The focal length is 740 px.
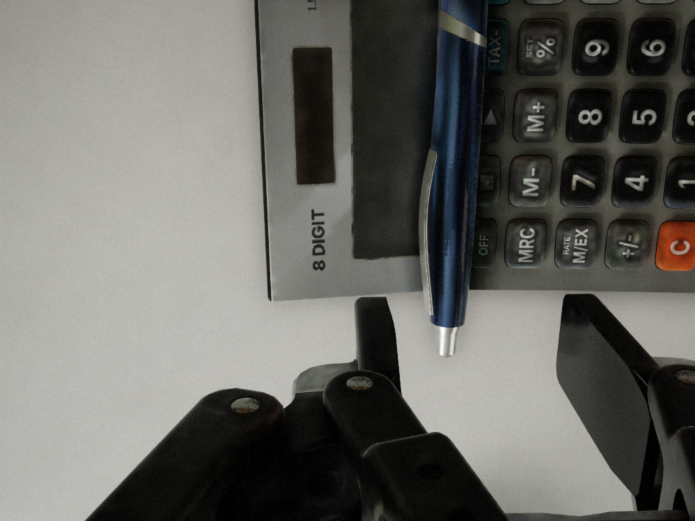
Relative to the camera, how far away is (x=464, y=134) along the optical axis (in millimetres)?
190

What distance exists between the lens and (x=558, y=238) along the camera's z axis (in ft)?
0.684

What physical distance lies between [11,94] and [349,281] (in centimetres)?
12.2

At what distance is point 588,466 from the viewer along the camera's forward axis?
9.91 inches

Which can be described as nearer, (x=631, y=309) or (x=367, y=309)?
(x=367, y=309)

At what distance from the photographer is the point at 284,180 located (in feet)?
0.655

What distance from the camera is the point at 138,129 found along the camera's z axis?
0.755 ft

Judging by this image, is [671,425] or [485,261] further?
[485,261]

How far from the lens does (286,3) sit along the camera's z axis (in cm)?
18.6

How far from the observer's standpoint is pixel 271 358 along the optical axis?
0.827ft

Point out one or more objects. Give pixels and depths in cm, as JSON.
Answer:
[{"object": "blue pen", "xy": [446, 245], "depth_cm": 19.9}]

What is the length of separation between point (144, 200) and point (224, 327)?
0.163 feet

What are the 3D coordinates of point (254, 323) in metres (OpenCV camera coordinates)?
(-0.031, 0.021, 0.248)

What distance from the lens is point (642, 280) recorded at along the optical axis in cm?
21.2

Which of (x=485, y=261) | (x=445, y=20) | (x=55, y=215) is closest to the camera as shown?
(x=445, y=20)

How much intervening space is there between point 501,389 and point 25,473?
181 mm

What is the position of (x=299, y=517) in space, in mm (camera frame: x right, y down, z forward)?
(-8, 41, 118)

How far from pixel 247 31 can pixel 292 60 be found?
3.4cm
